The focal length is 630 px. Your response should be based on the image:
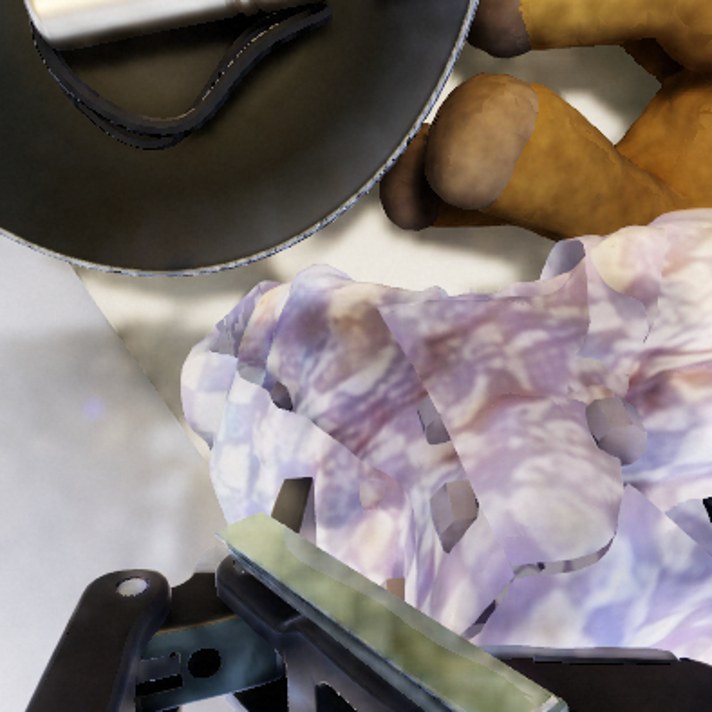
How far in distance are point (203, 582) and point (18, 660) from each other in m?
0.073

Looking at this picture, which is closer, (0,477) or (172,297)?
(0,477)

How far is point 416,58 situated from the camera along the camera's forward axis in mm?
182

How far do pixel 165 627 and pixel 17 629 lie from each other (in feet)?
0.254

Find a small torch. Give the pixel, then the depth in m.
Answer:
[107, 0], 0.188 m

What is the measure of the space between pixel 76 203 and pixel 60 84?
0.043 metres

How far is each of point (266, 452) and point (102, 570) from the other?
0.065m

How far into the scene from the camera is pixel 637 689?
0.277ft

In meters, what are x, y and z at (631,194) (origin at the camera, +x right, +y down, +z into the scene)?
(0.078, -0.046, 0.186)

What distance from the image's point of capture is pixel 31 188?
19.5 cm

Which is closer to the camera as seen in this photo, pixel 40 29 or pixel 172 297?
pixel 40 29

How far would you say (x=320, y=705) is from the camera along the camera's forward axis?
3.42 inches

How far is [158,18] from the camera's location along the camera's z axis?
194 mm

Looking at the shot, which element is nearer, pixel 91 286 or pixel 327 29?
pixel 327 29

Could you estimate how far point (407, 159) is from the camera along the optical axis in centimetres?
21.1

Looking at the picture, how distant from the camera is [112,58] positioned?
0.712 ft

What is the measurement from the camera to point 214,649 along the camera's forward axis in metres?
0.103

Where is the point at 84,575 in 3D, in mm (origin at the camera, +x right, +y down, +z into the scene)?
(-80, 64, 180)
